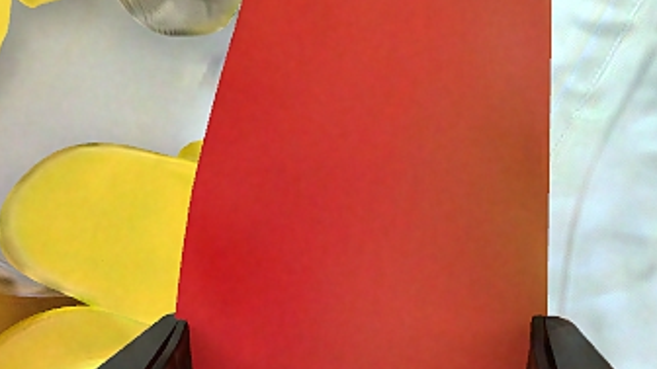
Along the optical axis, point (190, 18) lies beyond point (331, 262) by nineteen centimetres.
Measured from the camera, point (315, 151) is ten centimetres away.
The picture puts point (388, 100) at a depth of ten centimetres.
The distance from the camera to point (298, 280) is nine centimetres.
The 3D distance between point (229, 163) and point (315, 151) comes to one centimetre.
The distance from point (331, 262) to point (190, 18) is twenty centimetres.
